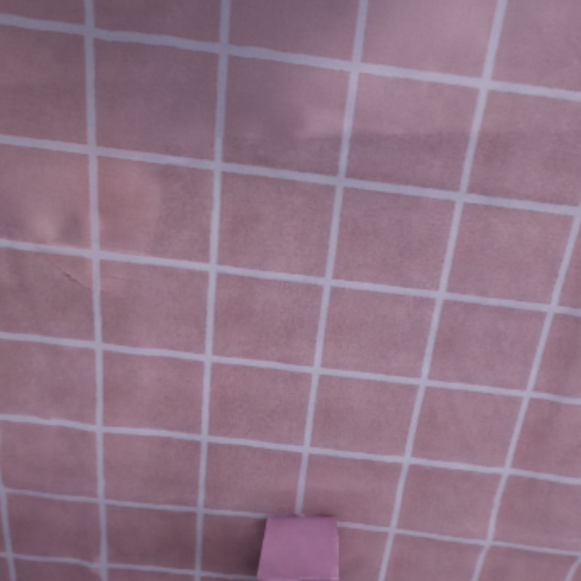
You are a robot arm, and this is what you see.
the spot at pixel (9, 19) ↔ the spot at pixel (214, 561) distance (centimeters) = 24
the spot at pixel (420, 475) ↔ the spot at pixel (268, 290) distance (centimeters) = 11
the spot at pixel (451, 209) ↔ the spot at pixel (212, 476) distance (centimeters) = 16
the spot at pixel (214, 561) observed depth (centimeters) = 18
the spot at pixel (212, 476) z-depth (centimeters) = 18
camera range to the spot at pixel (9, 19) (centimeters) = 15
